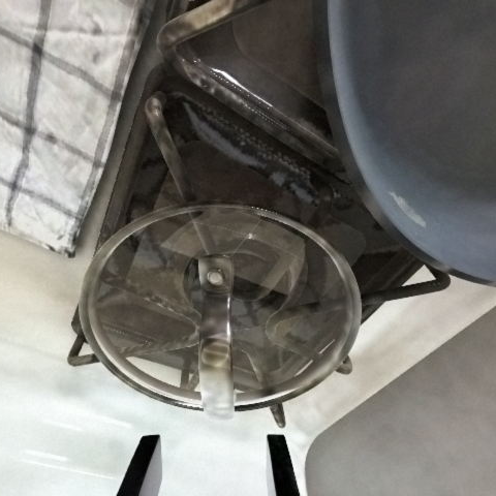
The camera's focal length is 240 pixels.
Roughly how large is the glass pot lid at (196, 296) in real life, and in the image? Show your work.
Real size ≈ 16.5 cm
Opposite edges: (93, 257), (348, 355)
Apparent size = √((348 - 93)² + (355 - 257)²) = 273 px
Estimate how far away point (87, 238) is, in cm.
17.2
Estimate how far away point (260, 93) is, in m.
0.143
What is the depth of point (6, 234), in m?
0.169
